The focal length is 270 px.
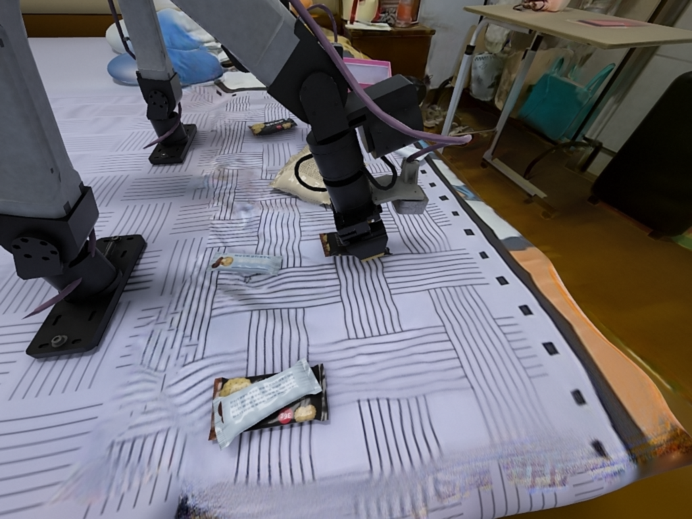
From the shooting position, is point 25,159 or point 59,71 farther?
point 59,71

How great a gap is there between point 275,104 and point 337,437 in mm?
960

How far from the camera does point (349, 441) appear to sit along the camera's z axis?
0.907 feet

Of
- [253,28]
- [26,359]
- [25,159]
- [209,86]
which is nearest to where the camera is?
[253,28]

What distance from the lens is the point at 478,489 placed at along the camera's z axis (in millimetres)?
263

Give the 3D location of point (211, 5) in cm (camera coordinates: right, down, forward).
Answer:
(-9.8, -18.4, 20.0)

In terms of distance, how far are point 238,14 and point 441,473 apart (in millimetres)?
430

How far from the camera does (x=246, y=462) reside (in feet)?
0.86

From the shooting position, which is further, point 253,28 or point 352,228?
point 352,228

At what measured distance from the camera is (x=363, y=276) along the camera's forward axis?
0.42 metres

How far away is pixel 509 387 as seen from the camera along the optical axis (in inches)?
12.27

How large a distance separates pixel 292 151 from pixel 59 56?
1292mm

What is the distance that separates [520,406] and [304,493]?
24.1 centimetres

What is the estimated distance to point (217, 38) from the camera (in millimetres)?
214

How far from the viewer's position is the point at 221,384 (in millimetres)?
303

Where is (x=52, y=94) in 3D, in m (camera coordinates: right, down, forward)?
(-1.000, -0.560, 0.935)

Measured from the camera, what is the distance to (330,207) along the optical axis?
1.748 feet
